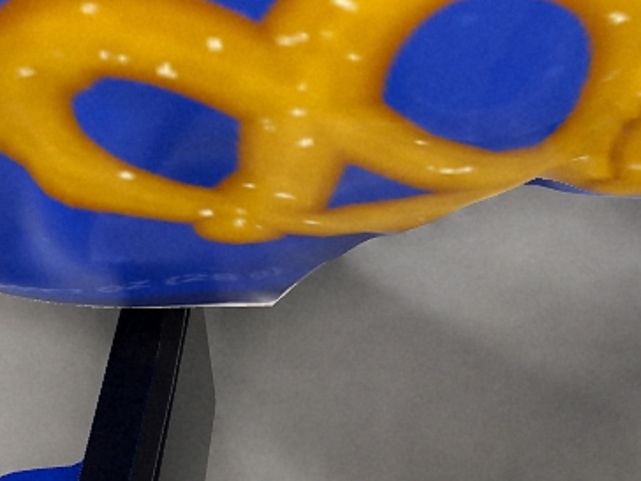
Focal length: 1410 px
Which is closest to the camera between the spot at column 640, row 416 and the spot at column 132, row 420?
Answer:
the spot at column 132, row 420
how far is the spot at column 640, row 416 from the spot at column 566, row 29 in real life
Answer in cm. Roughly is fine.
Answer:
9 cm
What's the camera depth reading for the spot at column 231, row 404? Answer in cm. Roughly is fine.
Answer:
17 cm
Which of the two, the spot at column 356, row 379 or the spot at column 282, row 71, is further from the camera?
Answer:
the spot at column 356, row 379
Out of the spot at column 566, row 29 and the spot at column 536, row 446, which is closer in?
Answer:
the spot at column 566, row 29
